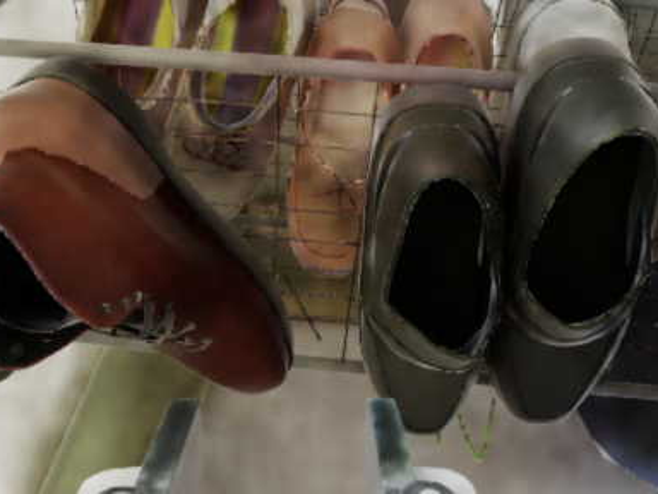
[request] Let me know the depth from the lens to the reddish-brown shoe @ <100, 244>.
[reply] roughly 0.355 m
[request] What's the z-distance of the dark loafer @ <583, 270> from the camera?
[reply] roughly 0.472 m
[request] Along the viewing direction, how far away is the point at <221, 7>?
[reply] roughly 0.509 m
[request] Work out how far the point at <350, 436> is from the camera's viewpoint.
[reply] roughly 0.829 m
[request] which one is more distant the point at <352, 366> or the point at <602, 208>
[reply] the point at <352, 366>
